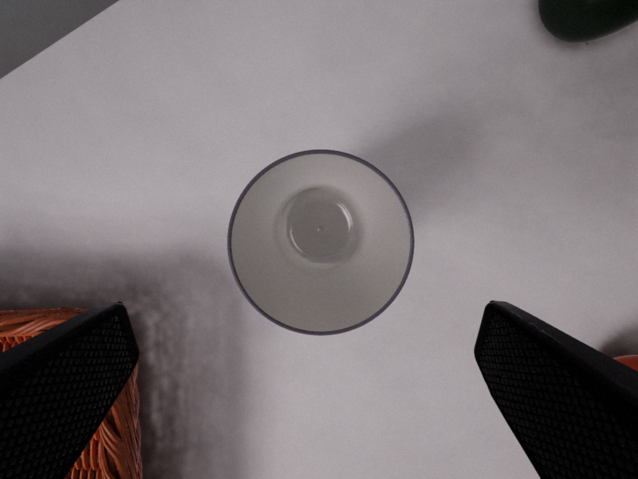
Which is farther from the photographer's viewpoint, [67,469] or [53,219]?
[53,219]

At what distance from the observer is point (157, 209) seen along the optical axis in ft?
0.656

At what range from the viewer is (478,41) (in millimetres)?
189

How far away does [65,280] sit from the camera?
0.205m

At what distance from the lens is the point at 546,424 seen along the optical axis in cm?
6.1

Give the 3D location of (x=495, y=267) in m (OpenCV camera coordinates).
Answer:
(0.126, 0.020, 0.204)

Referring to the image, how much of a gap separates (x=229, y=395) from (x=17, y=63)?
1.352ft

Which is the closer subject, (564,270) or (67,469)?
(67,469)

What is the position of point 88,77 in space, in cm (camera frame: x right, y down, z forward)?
(-15.5, -10.8, 19.1)

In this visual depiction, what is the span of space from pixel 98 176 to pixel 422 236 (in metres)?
0.230

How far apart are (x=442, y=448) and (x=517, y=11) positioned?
313mm

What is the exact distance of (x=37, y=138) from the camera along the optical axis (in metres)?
0.195

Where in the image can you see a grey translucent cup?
(315, 213)

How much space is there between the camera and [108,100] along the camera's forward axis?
193mm

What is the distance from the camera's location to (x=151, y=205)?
0.655 feet

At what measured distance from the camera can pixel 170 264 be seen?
0.204 m

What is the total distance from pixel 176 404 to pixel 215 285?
97 millimetres
